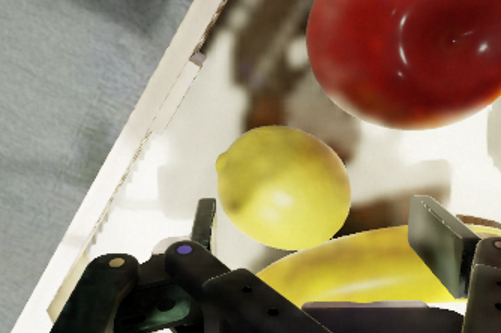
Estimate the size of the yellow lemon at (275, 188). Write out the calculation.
Actual span: about 5.7 cm
Endpoints: (216, 188), (351, 188)
Span in the image = 351 - 216 = 135 px
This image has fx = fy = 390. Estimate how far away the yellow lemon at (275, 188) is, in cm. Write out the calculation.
Distance = focal length * actual span / span in the image = 390 * 5.7 / 135 = 16.5 cm
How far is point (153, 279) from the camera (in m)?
0.109
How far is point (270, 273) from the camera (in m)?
0.200
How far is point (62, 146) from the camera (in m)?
0.986
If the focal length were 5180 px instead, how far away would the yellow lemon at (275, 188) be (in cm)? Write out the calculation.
Distance = focal length * actual span / span in the image = 5180 * 5.7 / 135 = 218.7 cm
